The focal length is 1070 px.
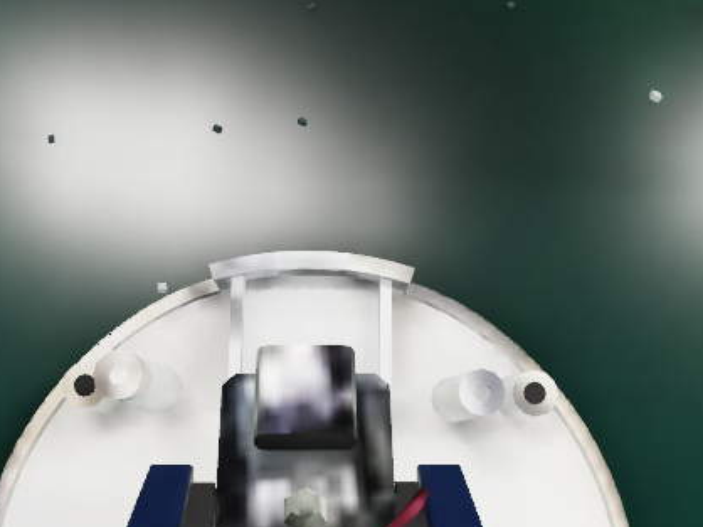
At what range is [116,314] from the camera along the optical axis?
147 mm

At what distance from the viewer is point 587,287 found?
0.491 ft

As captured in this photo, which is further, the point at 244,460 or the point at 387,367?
the point at 387,367

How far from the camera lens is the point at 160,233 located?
149mm

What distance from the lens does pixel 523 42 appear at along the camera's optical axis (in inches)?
6.10

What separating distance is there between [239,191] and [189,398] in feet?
0.097

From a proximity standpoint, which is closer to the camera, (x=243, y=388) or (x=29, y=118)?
(x=243, y=388)

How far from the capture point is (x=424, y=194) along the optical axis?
15.1 cm

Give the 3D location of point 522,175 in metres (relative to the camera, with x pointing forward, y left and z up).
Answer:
(0.152, -0.024, 0.012)

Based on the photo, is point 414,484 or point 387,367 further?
point 387,367

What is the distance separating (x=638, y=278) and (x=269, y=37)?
0.062m

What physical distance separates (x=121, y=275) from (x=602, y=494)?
0.070m

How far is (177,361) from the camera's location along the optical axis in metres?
0.143

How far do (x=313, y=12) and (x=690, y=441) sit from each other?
7.9cm

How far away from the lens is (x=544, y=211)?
0.151m

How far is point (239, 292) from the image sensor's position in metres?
0.132

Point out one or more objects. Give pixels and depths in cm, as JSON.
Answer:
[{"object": "small wired component", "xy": [283, 443], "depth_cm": 9.1}]

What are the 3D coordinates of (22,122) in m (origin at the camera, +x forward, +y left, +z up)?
(0.150, 0.047, 0.020)
